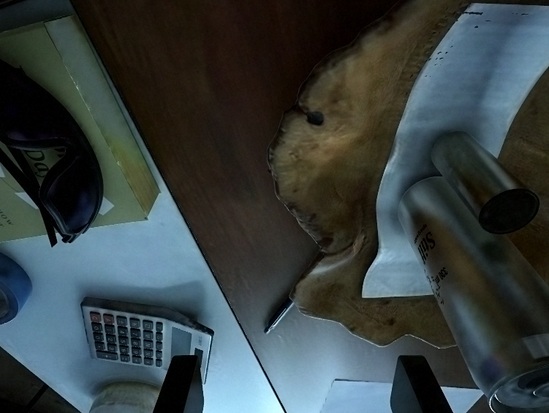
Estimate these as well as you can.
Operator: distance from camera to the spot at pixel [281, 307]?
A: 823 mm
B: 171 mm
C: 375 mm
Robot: C
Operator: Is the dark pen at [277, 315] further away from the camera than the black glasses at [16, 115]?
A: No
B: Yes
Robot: B
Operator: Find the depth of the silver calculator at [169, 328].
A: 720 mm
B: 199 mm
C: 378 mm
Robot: C
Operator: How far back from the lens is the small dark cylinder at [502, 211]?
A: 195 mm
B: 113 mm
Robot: A
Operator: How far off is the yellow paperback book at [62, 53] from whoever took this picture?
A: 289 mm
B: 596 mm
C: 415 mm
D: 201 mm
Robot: D
